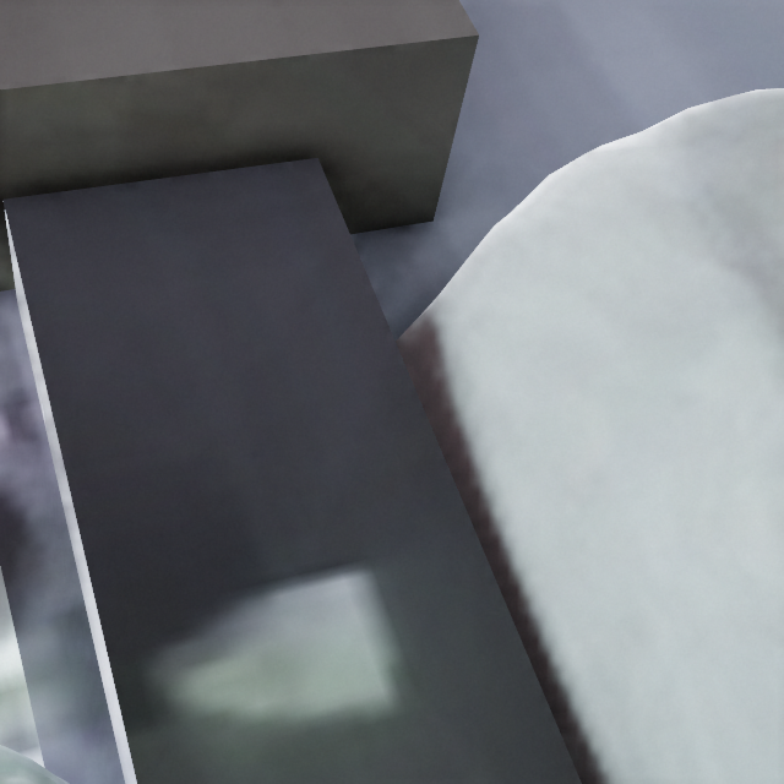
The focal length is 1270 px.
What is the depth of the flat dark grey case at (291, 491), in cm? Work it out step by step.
Actual span ~ 13.8 cm
Endpoints: (71, 541), (444, 457)
Span in the image = sqrt((444 - 71)**2 + (541 - 457)**2) = 382 px
Depth = focal length * actual span / span in the image = 1270 * 13.8 / 382 = 45.9 cm
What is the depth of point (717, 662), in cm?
38.2
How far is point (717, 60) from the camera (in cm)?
75.4
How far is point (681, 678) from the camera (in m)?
0.392
